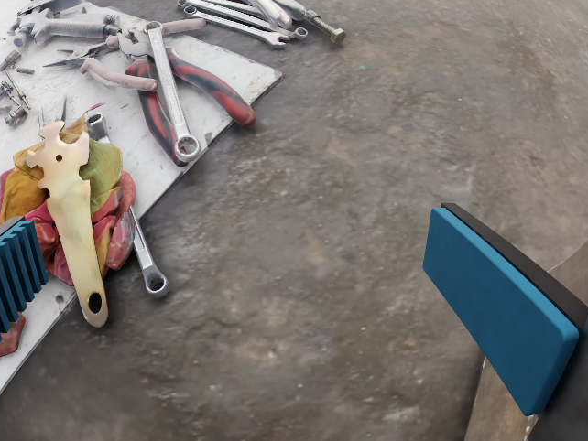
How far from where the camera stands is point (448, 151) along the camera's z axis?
337mm

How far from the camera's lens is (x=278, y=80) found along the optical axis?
0.36m

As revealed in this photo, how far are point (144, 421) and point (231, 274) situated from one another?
0.12 m

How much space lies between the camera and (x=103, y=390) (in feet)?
0.78

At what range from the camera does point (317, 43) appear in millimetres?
393

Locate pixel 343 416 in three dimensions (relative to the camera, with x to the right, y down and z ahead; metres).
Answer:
(0.035, 0.126, 0.239)

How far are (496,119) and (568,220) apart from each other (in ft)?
0.39

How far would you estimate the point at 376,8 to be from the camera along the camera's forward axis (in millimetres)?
429

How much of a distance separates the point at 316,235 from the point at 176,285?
0.11 meters

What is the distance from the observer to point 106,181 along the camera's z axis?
0.27 m

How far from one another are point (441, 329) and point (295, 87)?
0.798ft

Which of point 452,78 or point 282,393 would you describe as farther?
point 452,78

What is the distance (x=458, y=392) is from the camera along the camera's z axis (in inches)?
9.74

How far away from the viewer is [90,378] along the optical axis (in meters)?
0.24

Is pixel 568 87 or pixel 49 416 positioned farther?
pixel 568 87

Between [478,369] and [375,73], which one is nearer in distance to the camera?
[478,369]

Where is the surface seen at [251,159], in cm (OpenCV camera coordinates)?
(-3.4, -5.0, 32.3)
